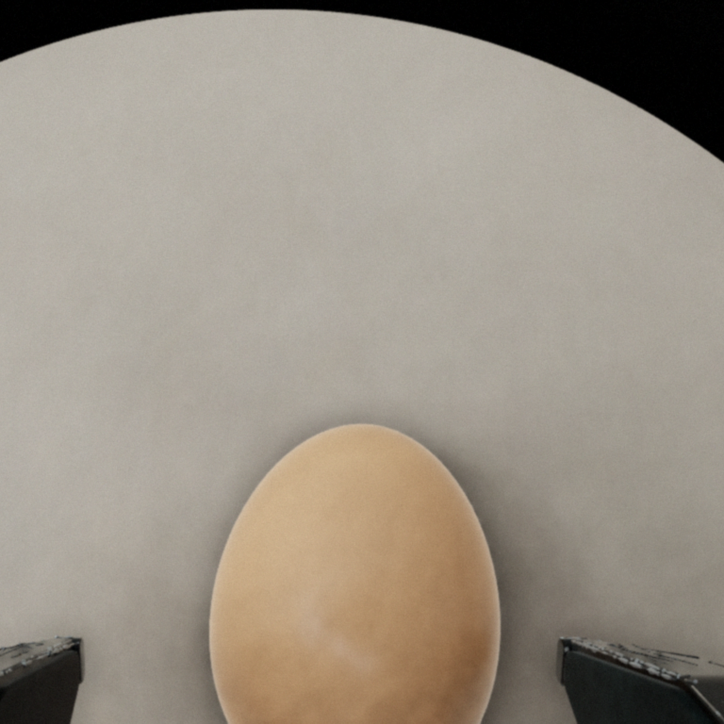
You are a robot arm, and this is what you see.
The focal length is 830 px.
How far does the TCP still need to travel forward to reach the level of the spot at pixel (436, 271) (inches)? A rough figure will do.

2 in

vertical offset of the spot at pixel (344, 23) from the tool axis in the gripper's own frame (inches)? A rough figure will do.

up 4 in

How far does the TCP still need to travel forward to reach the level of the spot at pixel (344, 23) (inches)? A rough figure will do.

3 in

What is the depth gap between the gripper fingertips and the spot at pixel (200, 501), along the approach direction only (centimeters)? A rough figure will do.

4 cm

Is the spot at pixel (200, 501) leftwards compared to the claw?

yes

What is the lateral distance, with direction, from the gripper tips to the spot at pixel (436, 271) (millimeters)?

right 24 mm

